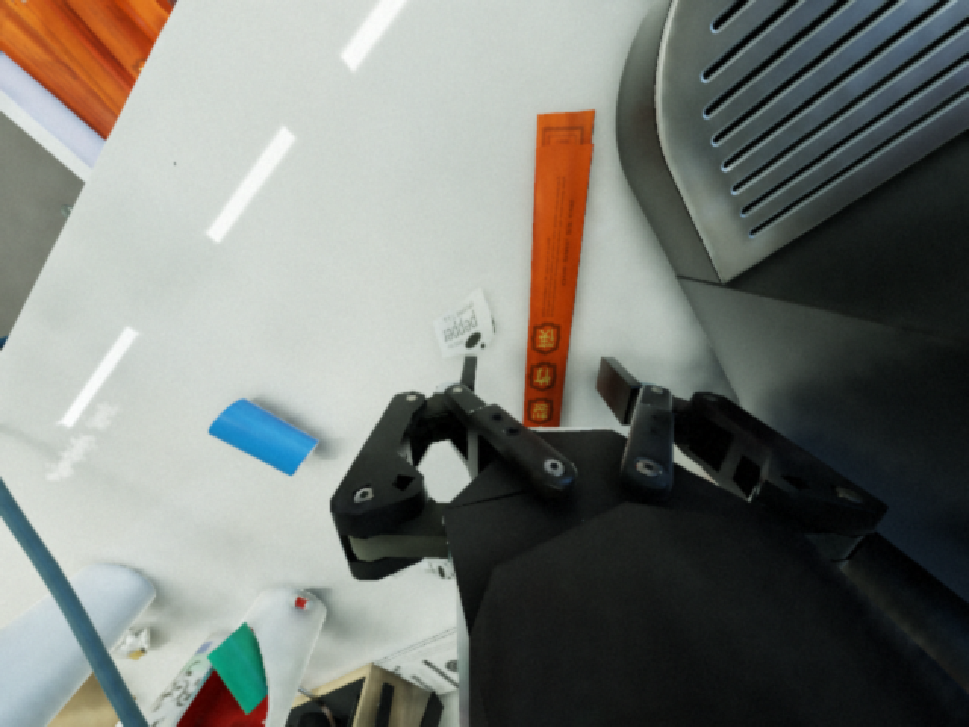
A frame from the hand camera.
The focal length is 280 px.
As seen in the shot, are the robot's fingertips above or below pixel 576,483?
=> above
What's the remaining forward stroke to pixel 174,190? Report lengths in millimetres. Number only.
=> 27
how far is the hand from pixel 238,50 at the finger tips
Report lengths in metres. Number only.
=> 0.214
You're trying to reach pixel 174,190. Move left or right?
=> left
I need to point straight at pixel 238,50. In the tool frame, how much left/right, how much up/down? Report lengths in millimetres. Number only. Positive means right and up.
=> -147, 154
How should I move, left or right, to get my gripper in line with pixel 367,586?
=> left
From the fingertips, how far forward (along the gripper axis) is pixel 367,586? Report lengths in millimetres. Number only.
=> 23
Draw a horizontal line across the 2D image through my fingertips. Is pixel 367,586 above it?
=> no
